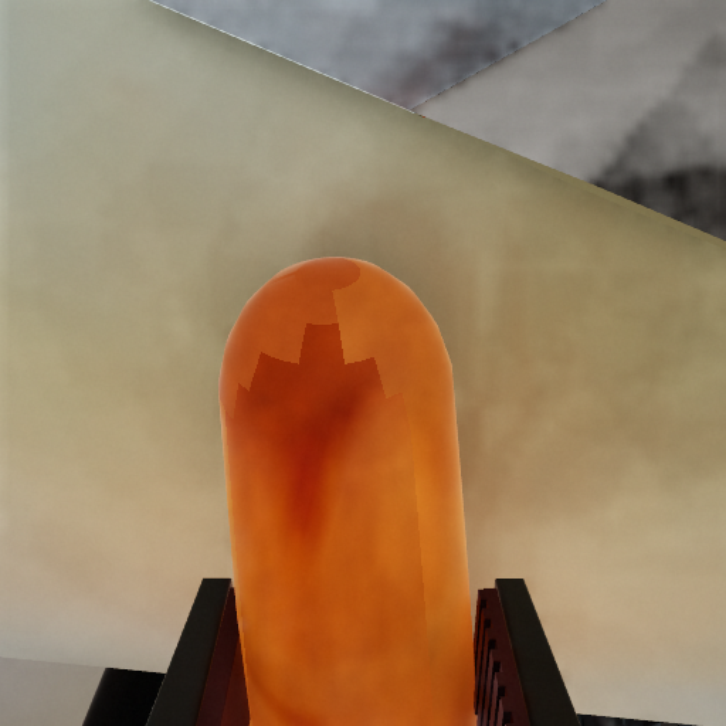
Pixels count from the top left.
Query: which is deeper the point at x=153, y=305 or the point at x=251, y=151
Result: point at x=153, y=305
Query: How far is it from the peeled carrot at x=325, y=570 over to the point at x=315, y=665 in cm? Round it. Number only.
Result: 2
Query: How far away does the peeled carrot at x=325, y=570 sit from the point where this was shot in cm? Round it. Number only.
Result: 8
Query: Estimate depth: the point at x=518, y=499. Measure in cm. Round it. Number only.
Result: 14
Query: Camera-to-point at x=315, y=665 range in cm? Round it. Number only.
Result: 9
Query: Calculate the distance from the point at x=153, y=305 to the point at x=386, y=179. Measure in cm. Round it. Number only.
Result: 4
